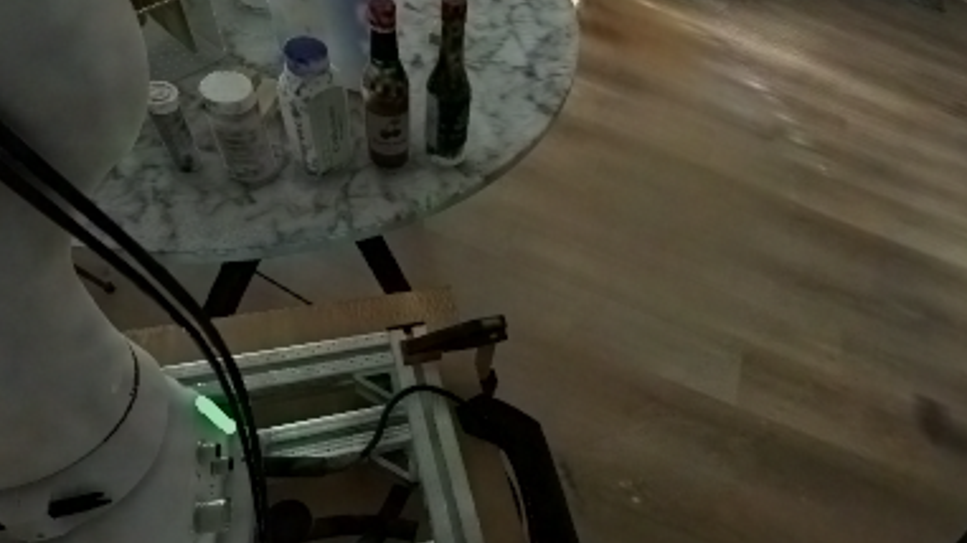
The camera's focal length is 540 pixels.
The blue capped white bottle at (313, 150) measures 66 millimetres across.
The white lidded jar at (244, 158) lies at roughly 563 millimetres from the camera.
